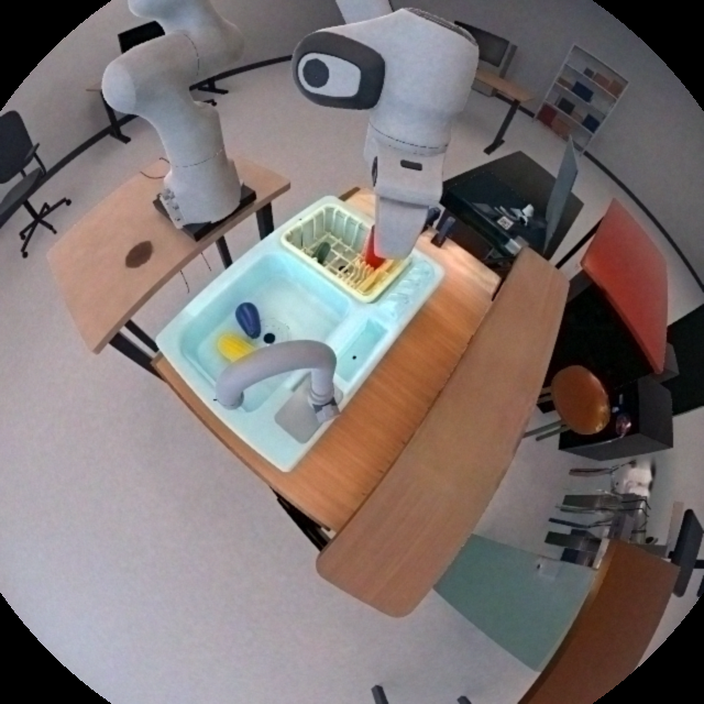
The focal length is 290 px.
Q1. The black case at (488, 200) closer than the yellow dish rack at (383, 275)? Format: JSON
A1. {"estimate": false}

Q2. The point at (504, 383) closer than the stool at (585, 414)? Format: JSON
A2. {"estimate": true}

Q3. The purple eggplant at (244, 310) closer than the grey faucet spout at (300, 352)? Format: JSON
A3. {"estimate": false}

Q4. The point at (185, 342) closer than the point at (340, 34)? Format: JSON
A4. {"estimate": false}

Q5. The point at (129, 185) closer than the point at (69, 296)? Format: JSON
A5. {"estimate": false}

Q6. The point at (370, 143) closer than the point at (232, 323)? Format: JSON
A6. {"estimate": true}

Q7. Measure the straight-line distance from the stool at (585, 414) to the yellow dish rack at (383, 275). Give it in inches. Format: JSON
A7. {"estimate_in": 37.6}

